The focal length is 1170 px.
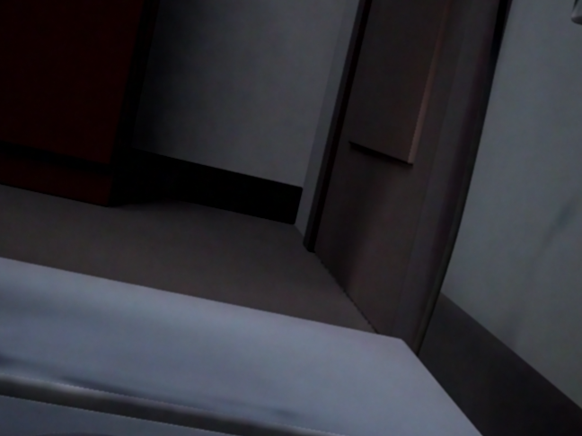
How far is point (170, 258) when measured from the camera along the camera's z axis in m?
1.585

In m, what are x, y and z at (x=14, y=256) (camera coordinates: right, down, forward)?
(-0.312, 0.044, 1.339)

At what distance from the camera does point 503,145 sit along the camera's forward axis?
3.424 feet

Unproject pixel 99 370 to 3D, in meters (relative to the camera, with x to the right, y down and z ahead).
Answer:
(-0.064, 0.051, 0.392)

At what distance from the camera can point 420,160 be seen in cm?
133.2

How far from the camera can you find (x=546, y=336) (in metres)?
0.826

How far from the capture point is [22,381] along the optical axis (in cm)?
36.2

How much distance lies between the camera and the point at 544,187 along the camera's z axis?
90.5 centimetres

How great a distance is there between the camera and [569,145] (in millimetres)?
869

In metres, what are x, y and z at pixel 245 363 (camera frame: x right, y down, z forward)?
(-0.017, 0.056, 0.451)

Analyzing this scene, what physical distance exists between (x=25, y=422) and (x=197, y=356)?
130 millimetres

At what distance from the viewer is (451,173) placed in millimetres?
1139

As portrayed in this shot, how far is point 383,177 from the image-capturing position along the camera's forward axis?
5.040 feet
